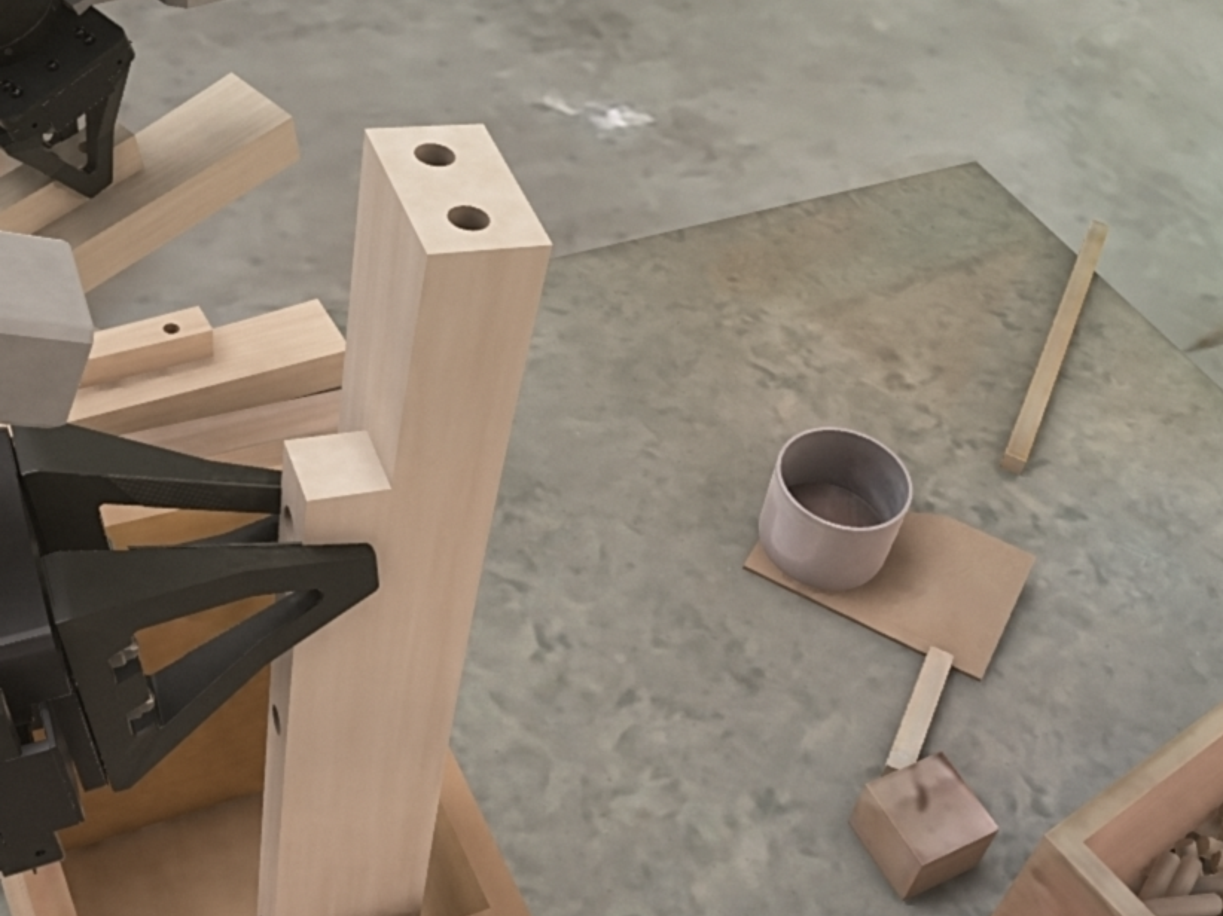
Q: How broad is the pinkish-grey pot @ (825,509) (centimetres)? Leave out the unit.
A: 7.7
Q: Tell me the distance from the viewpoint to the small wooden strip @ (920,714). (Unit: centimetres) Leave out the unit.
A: 90.9
